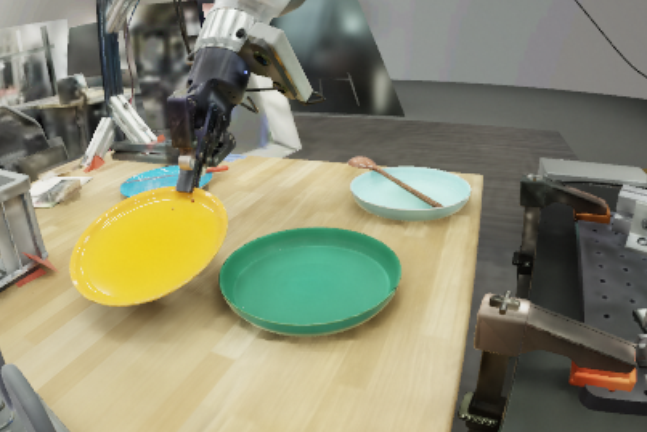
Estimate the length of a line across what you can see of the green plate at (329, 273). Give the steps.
Actual span ~ 18.3 cm
Edge pixels: (218, 281), (399, 281)
Span in the image = 399 - 218 = 181 px
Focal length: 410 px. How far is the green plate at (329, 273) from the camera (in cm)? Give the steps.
Depth = focal length * actual span / span in the image = 410 * 18.3 / 181 = 41.5 cm
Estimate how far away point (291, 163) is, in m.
0.82
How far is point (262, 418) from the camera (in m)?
0.25
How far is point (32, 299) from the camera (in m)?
0.35
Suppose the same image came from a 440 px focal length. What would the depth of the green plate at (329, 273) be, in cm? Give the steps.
Depth = focal length * actual span / span in the image = 440 * 18.3 / 181 = 44.5 cm
